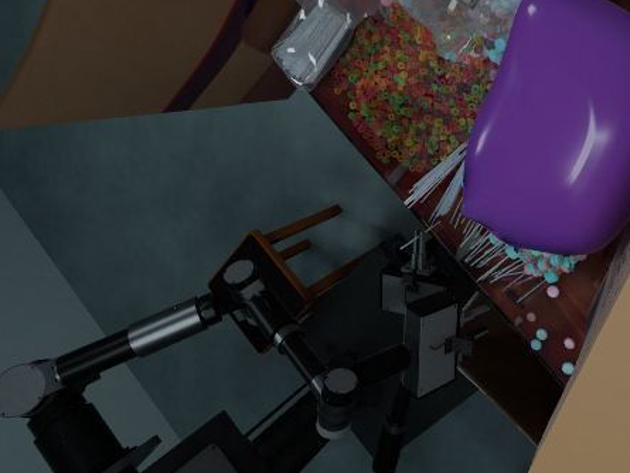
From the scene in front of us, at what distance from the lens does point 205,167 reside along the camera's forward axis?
2.52 m

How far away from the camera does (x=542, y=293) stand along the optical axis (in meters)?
1.05

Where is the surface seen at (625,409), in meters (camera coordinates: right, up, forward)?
(0.307, -0.173, 0.498)

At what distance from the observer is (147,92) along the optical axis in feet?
3.84

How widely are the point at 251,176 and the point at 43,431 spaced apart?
1.35 meters

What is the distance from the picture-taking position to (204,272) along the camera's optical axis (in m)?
2.71

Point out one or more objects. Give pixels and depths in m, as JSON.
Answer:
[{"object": "purple container", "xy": [606, 108], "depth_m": 0.563}]

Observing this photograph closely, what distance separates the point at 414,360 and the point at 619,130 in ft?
1.63

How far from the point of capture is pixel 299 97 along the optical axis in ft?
6.90

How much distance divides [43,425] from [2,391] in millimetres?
89

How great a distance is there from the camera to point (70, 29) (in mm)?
915

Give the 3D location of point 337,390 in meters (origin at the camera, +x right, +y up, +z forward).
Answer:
(0.050, -0.210, 0.836)

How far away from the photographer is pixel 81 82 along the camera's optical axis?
3.418 feet

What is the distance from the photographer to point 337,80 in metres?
1.20
